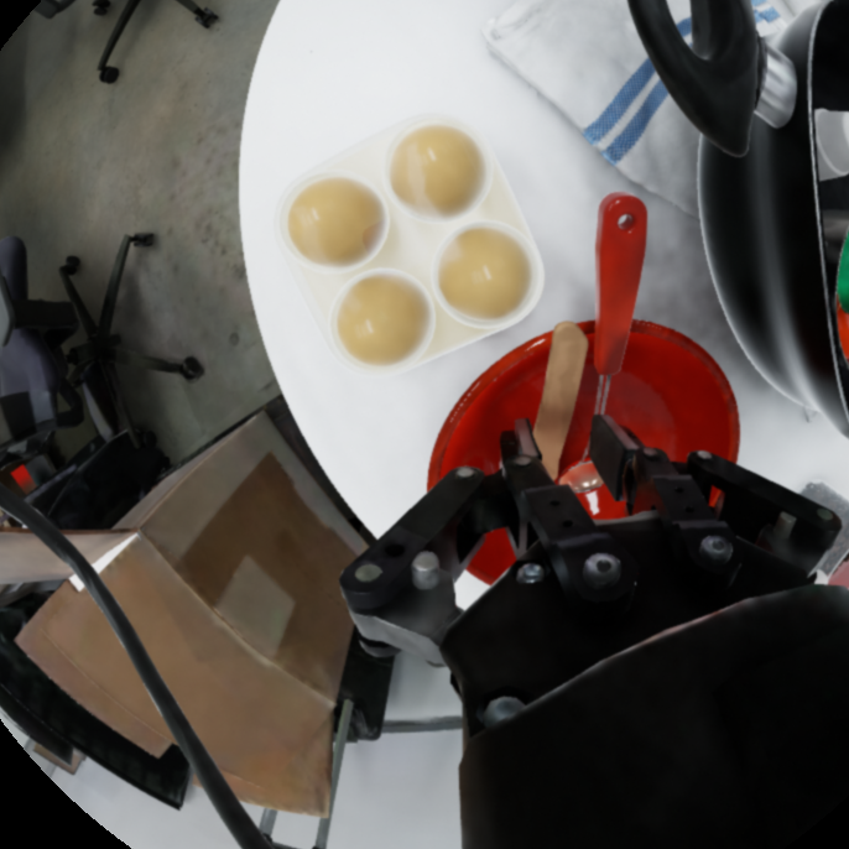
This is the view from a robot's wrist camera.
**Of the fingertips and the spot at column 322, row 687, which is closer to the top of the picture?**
the fingertips

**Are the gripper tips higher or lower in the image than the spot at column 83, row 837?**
higher

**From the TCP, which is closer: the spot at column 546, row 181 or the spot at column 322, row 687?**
spot at column 546, row 181

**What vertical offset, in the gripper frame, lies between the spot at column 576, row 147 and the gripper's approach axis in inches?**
5.4 up

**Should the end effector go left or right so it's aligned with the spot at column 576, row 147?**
right

